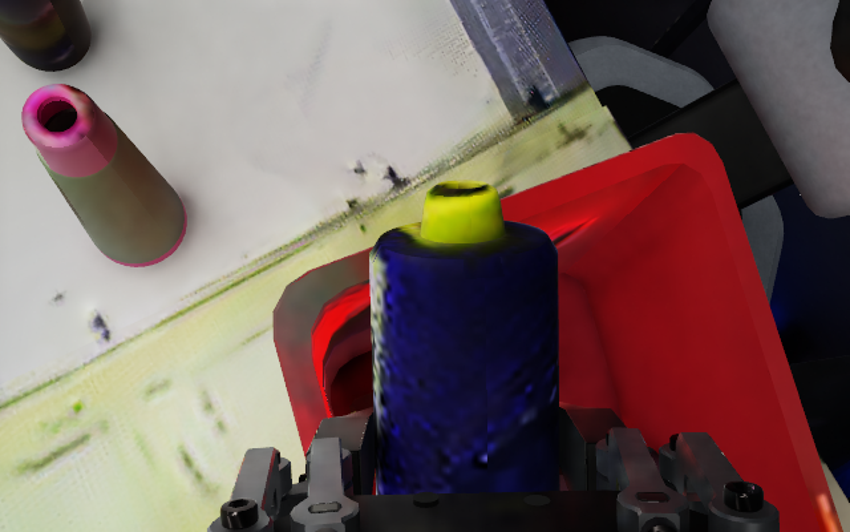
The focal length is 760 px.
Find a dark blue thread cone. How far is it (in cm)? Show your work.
Location: (478, 270)
Edge pixels: (372, 338), (559, 334)
Apparent size = sqrt((559 - 372)**2 + (338 - 334)**2) = 187 px
True size ~ 4.7 cm
Distance from the camera = focal length * true size / apparent size = 760 * 4.7 / 187 = 19.1 cm
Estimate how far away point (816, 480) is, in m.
0.333
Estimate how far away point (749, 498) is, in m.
0.112
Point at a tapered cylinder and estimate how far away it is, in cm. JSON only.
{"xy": [125, 197], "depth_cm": 34.0}
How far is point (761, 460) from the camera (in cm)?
35.6
